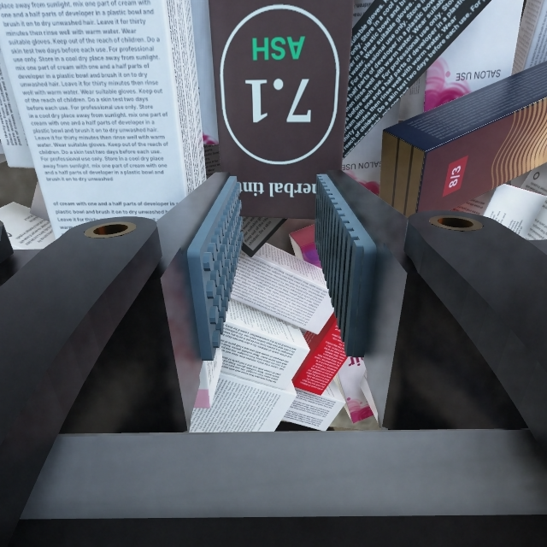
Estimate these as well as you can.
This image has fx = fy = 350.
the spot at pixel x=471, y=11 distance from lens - 12.0 cm
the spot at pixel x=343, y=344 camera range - 22.6 cm
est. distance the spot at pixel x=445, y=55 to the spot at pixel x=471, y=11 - 4.4 cm
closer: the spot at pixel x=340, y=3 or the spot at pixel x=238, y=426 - the spot at pixel x=340, y=3
